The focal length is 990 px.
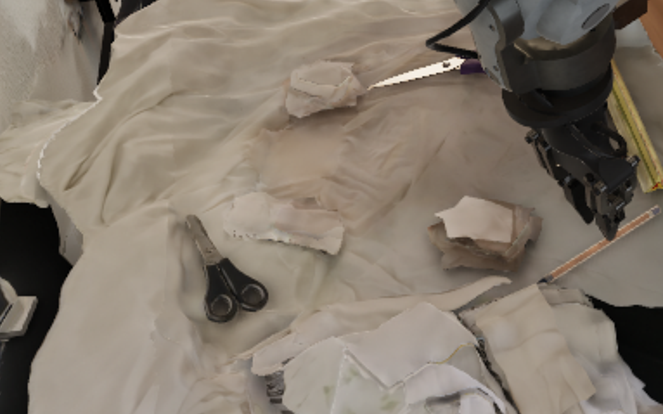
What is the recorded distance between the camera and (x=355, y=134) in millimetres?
1008

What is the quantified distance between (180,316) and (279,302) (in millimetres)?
92

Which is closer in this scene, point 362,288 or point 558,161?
point 558,161

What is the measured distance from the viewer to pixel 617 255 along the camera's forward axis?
84.8cm

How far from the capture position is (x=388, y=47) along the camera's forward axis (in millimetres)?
1092

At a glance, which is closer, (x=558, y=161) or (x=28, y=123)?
(x=558, y=161)

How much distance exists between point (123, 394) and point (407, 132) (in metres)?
0.398

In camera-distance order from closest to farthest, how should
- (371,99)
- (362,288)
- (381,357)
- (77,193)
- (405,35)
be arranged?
(381,357) → (362,288) → (77,193) → (371,99) → (405,35)

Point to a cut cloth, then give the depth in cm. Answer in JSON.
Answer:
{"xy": [321, 236], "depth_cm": 90.4}

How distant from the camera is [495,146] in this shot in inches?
37.98

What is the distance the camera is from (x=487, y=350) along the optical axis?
0.773 m

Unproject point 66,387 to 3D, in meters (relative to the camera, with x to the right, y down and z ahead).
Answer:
(-0.206, 0.140, 0.792)

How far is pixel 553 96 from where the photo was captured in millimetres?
675

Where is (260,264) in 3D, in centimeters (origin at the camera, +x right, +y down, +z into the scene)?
(-6.2, 5.0, 87.9)

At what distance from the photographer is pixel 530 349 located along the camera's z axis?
2.489 feet

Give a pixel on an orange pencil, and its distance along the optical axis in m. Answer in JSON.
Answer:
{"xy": [553, 274], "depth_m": 0.835}

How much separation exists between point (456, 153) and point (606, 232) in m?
0.207

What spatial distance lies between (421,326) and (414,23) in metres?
0.462

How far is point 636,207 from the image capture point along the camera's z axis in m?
0.883
